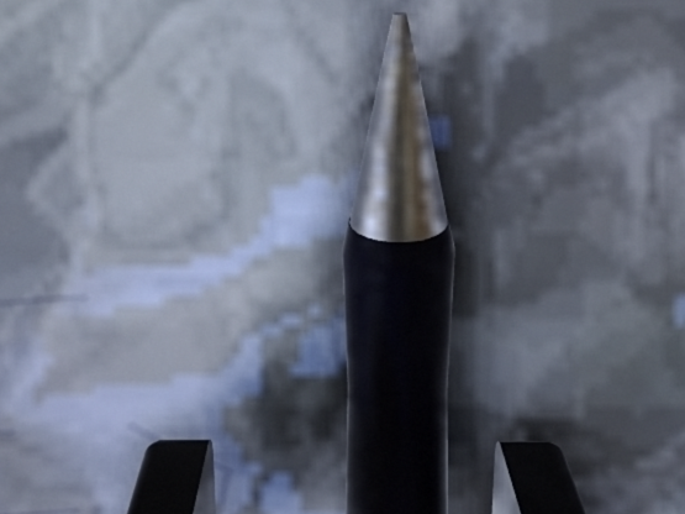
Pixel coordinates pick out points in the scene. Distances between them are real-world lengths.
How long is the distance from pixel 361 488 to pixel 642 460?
36 millimetres

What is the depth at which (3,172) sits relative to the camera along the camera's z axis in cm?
10.0

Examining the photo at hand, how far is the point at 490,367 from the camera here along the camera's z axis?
0.387 ft

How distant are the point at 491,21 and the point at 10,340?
0.060m

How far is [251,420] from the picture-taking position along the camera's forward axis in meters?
0.121

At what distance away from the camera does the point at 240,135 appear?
10.3 cm

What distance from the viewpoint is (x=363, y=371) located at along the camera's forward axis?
10.4 cm

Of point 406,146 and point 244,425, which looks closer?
point 406,146

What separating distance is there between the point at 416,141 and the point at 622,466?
0.174 ft

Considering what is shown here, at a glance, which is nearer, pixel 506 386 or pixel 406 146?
pixel 406 146

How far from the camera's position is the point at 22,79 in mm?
97

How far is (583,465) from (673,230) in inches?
1.25

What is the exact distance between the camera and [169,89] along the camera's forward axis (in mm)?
100

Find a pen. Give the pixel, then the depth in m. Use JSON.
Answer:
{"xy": [381, 271], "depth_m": 0.098}

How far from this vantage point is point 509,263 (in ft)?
0.368

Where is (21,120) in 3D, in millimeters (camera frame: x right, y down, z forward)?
(-31, -13, 99)

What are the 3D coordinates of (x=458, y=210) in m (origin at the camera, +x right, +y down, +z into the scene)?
(0.012, -0.005, 0.110)
